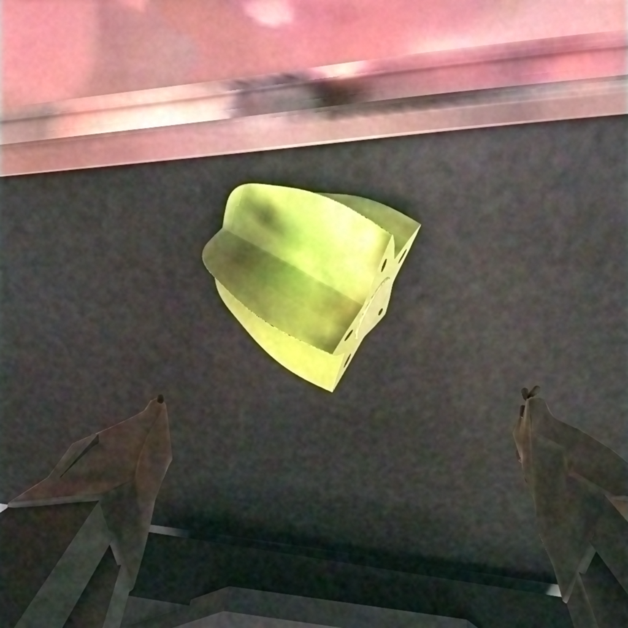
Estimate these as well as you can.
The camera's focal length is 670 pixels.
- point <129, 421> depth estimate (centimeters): 10.2
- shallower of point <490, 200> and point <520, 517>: point <490, 200>
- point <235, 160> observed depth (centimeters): 17.1
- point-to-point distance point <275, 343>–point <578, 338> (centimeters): 8.9
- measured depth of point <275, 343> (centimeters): 17.1
